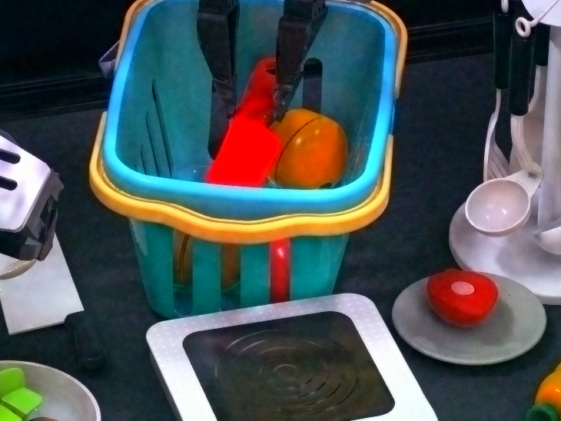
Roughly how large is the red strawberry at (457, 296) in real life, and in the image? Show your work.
True size ≈ 4.5 cm
Edge pixels: (426, 290), (494, 304)
Size in pixels = √((494 − 426)² + (304 − 290)²) = 69 px
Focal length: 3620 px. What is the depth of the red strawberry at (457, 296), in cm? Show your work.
Depth = focal length × true size / size in pixels = 3620 × 4.5 / 69 = 236.1 cm
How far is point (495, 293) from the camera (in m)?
2.368
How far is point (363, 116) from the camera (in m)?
2.461
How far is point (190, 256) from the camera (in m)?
2.342
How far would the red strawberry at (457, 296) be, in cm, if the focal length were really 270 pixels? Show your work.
Depth = focal length × true size / size in pixels = 270 × 4.5 / 69 = 17.6 cm
